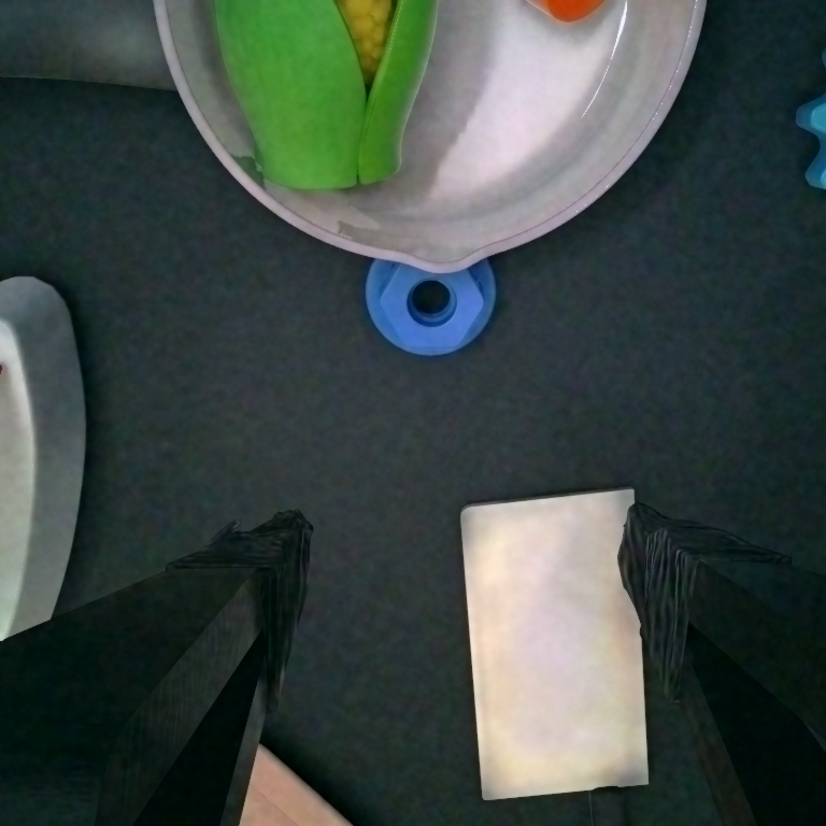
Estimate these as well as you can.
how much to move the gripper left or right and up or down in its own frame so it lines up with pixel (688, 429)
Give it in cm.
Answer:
7.0 centimetres to the right / 3.8 centimetres down
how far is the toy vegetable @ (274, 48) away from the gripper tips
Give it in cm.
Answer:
10.2 centimetres
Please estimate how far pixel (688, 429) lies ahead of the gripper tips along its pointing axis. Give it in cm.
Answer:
10.4 centimetres
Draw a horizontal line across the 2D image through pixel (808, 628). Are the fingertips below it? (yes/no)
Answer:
no
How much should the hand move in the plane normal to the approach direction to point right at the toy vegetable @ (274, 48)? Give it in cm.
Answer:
3.6 centimetres to the left / 6.6 centimetres up
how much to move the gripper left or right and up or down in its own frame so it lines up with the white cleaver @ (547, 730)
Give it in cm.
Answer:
3.4 centimetres to the right / 13.8 centimetres down
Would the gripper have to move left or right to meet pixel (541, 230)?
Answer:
right
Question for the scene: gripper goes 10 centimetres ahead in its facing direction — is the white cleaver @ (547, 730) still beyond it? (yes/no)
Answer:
no
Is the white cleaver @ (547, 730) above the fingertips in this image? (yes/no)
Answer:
no
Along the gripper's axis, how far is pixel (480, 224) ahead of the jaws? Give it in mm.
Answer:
98 millimetres
